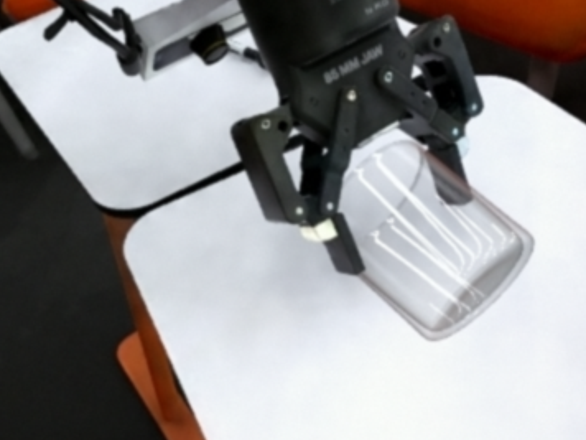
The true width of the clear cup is 3.0 in.
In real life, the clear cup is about 4.4 in long.
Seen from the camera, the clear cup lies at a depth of 11.6 in.
